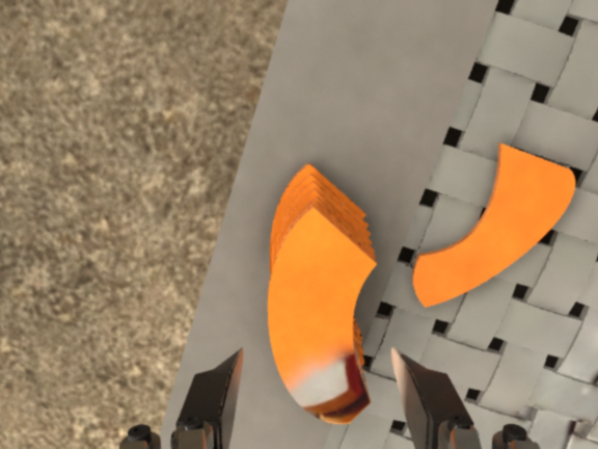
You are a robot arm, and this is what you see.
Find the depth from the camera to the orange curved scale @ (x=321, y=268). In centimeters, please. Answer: About 24.3 cm.
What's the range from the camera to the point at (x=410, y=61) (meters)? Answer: Its depth is about 0.262 m.
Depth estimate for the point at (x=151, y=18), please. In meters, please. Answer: Estimated at 0.618 m.
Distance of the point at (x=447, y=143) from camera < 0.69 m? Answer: yes
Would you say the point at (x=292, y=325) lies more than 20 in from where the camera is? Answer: no
